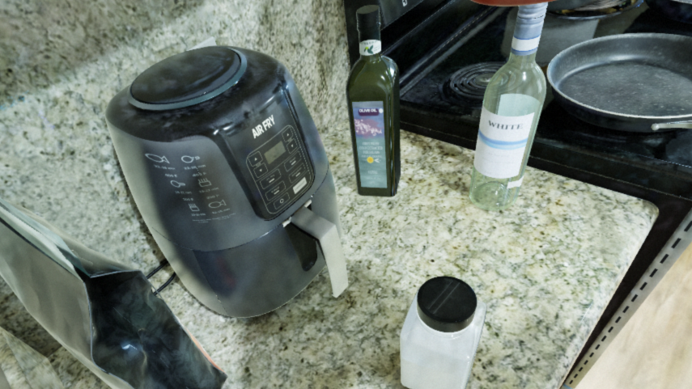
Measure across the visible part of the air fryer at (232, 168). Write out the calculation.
True size ≈ 25.3 cm
Endpoints: (141, 214), (316, 127)
Apparent size = √((316 − 141)² + (214 − 127)²) = 195 px
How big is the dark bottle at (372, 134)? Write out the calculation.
True size ≈ 28.0 cm
Endpoints: (371, 26), (374, 196)
Apparent size = √((374 − 371)² + (196 − 26)²) = 170 px
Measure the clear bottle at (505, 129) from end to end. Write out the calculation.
True size ≈ 27.7 cm
Endpoints: (484, 208), (536, 17)
Apparent size = √((536 − 484)² + (208 − 17)²) = 198 px
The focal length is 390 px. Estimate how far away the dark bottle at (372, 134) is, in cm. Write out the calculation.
Distance = focal length × true size ÷ apparent size = 390 × 28.0 ÷ 170 = 64.2 cm
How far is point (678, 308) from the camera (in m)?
1.392
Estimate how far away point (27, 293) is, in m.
0.389
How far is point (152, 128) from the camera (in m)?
0.417
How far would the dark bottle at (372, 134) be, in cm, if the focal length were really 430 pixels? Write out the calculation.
Distance = focal length × true size ÷ apparent size = 430 × 28.0 ÷ 170 = 70.8 cm
